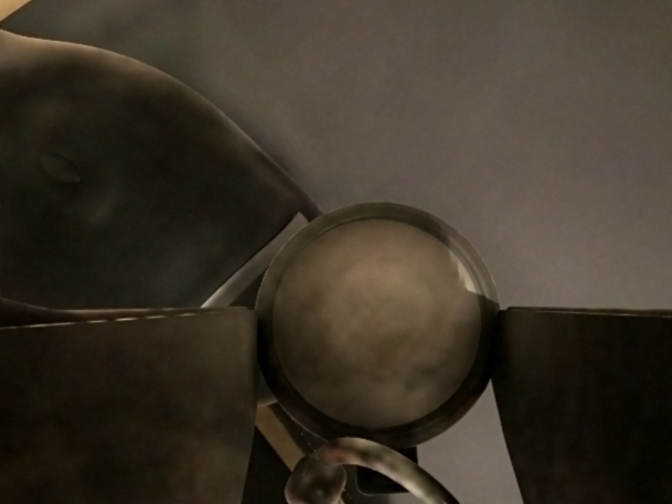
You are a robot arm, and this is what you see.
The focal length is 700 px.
Q: The round metallic disc near [369, 299] closer than 2 inches to the lens?
A: Nope.
Q: pixel [606, 489] vs pixel [51, 98], which is further away
A: Pixel [51, 98].
Q: What's nearer the camera in this picture, pixel [550, 308] or pixel [427, 446]?
A: Pixel [550, 308].
Q: What's the camera depth reading for pixel [220, 420] (inches)? Round it. Say it as you would aloud.
A: Three inches.
Q: How much further from the camera does pixel [446, 66] appear to be than pixel [147, 293] (inches)? Round it. Say it as you would aloud.
A: Two inches.
